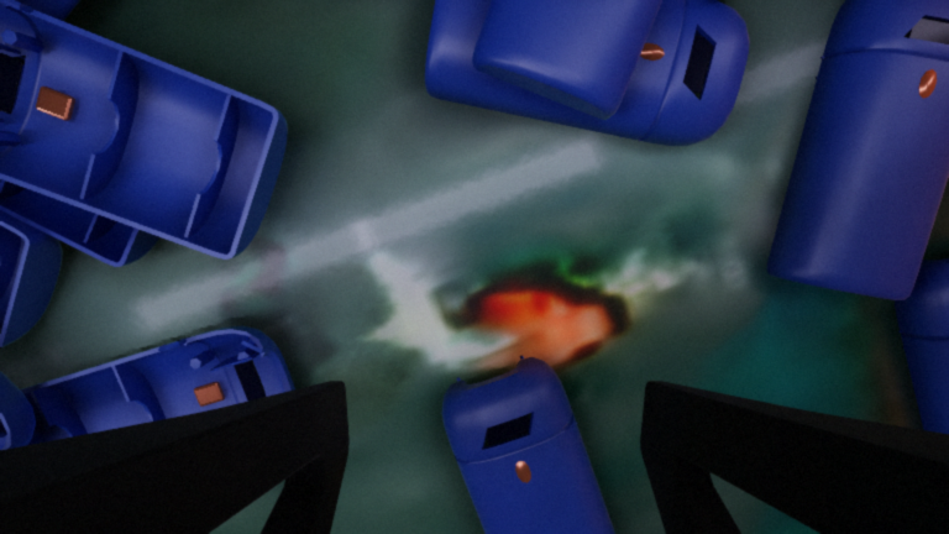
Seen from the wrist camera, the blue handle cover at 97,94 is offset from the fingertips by 4 inches left.
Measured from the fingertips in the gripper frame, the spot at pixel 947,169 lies 5 inches right, 2 inches up and 3 inches forward.
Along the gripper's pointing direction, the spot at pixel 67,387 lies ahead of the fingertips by 3 inches.
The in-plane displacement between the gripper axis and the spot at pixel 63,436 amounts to 6 inches left and 2 inches down.
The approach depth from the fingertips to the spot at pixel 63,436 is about 3 inches.
